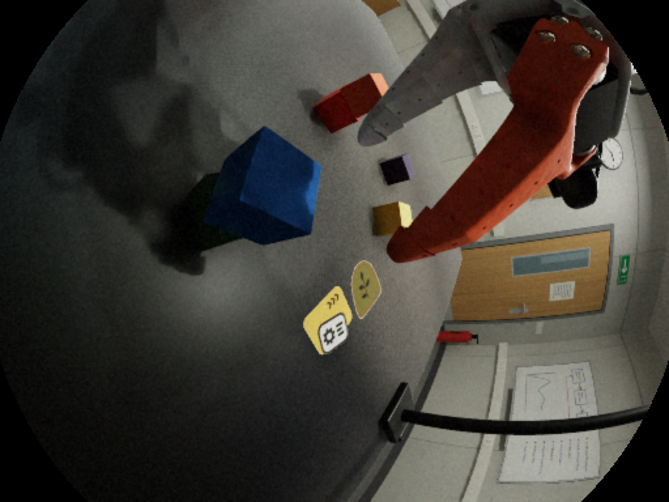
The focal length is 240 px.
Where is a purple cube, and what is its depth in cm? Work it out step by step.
Location: (405, 167)
Edge pixels: (393, 156), (401, 181)
Apparent size = sqrt((401 - 393)**2 + (181 - 156)**2) = 26 px
True size ~ 3.0 cm
Depth = focal length * true size / apparent size = 240 * 3.0 / 26 = 27.7 cm
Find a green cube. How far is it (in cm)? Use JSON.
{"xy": [194, 198], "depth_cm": 9.4}
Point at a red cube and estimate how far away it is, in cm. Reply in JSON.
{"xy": [332, 103], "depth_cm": 17.4}
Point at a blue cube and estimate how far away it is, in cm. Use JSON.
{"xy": [268, 167], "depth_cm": 7.1}
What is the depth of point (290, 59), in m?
0.17
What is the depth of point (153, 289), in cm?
8.5
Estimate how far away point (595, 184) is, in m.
0.07
